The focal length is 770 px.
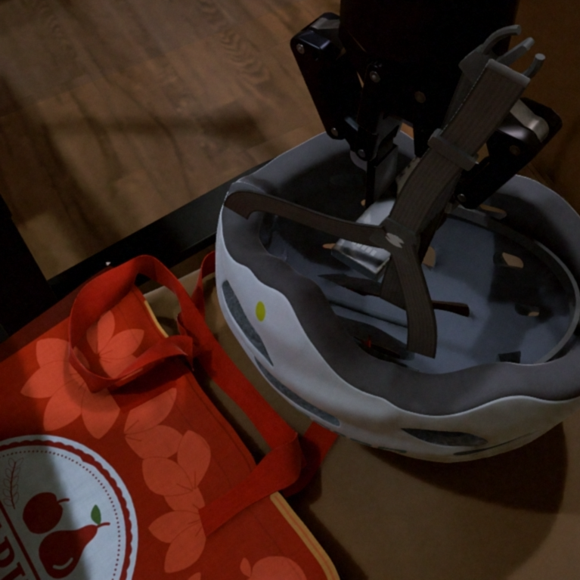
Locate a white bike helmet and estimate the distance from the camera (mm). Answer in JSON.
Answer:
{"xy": [264, 235], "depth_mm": 481}

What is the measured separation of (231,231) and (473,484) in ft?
0.74

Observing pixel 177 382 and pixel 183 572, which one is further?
pixel 177 382

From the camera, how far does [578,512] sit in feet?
1.63

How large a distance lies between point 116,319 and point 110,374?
0.143 ft

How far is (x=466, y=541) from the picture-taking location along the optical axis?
18.76 inches

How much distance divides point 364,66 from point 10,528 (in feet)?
1.17

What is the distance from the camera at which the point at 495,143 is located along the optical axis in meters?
0.34

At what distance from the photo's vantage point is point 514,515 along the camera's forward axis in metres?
0.49

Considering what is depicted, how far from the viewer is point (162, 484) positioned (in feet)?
1.62

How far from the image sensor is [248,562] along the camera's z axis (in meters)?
0.45

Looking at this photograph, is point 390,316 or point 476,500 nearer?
point 476,500

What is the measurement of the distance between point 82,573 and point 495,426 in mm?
262

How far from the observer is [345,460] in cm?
50.4

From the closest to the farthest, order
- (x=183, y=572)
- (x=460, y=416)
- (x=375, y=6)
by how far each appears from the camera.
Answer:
(x=375, y=6), (x=460, y=416), (x=183, y=572)

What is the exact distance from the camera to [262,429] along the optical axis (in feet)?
1.70

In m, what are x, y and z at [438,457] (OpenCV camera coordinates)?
(0.088, 0.100, 0.459)

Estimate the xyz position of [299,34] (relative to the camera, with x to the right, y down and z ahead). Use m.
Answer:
(0.005, -0.125, 0.377)
